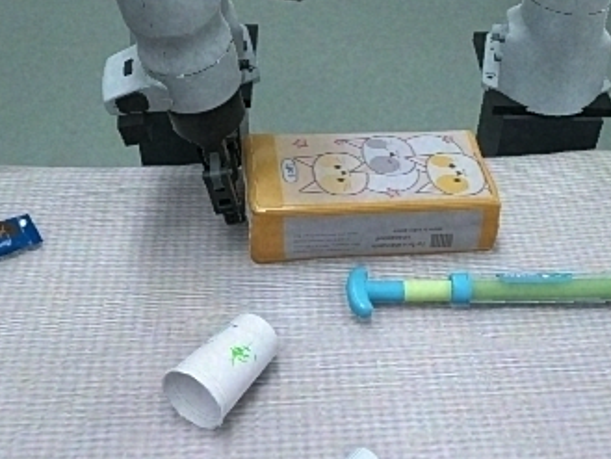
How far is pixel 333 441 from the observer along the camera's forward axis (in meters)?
0.746

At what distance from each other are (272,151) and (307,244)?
12.0 centimetres

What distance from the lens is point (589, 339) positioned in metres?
0.838

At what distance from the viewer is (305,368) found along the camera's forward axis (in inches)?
31.82

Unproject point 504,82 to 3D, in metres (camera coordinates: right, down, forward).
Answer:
(0.276, -0.203, 1.153)

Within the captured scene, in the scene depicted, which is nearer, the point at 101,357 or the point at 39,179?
the point at 101,357

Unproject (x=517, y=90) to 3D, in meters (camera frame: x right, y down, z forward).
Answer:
(0.291, -0.191, 1.141)

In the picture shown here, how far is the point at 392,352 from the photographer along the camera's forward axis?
0.824m

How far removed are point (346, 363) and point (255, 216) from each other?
0.184 metres

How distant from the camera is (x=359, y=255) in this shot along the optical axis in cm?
91.9

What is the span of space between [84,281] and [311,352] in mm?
257

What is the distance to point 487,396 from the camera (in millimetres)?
783

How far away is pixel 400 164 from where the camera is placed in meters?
0.934

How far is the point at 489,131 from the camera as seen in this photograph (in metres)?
1.230

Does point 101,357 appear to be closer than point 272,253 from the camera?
Yes

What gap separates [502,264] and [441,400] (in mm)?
208

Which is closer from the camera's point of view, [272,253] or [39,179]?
[272,253]
